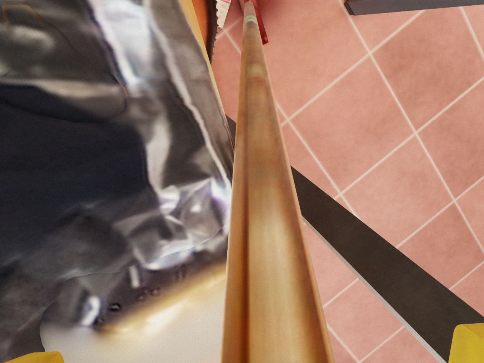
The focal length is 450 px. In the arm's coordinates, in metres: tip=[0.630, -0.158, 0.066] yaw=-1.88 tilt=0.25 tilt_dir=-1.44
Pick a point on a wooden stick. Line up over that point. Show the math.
Wooden stick: at (256, 303)
Where the gripper would land: (226, 281)
Gap right in the image ≈ 0.001 m
Gap up in the image ≈ 0.011 m (as if seen from straight overhead; perspective puts the point's pixel below the landing spot)
Image right, in the arm's axes = (cos(yaw), sin(yaw)) = (cos(-1.88), sin(-1.88)) = (-0.304, -0.953)
Image up, in the arm's axes = (-sin(yaw), cos(yaw)) = (0.953, -0.304)
Move = gap right × image right + gap up × image up = 0.001 × (-0.304, -0.953) + 0.011 × (0.953, -0.304) = (0.010, -0.004) m
New position = tip + move = (0.630, -0.158) + (0.010, -0.004) = (0.640, -0.162) m
Distance to move = √(0.010² + (-0.004)²) = 0.011 m
Lined up before moving (within 0.02 m)? 0.011 < 0.02, so yes
